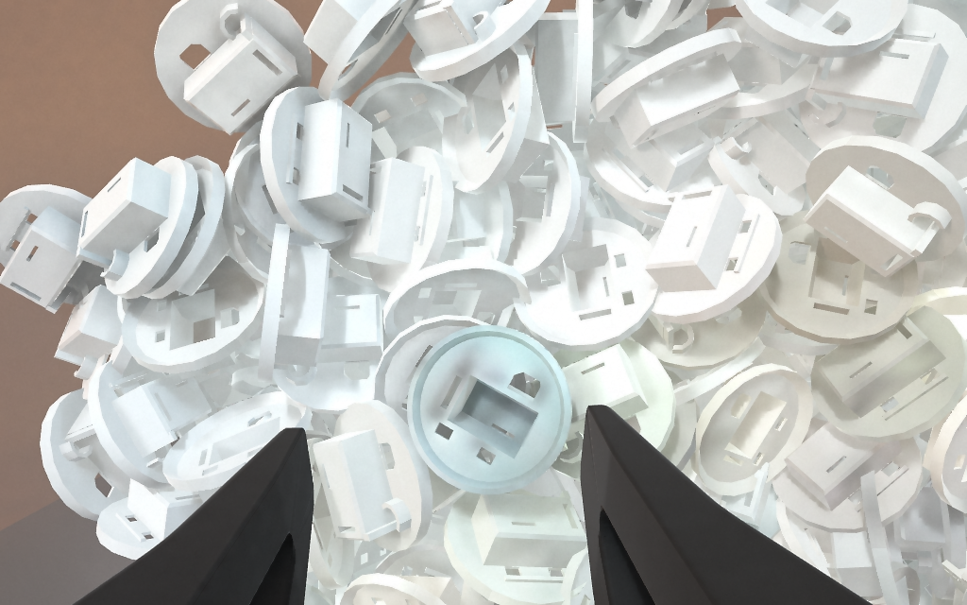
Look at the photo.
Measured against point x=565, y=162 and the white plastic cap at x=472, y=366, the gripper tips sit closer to the white plastic cap at x=472, y=366.
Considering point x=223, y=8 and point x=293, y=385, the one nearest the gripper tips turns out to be point x=293, y=385.
